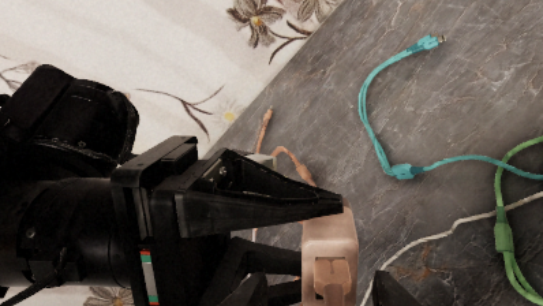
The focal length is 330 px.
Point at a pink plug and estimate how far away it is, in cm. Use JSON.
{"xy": [326, 286], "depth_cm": 13.1}
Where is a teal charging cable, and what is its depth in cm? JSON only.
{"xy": [408, 170], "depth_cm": 30.7}
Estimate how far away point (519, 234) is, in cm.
24.3
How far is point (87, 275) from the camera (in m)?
0.16
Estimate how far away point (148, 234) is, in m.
0.16
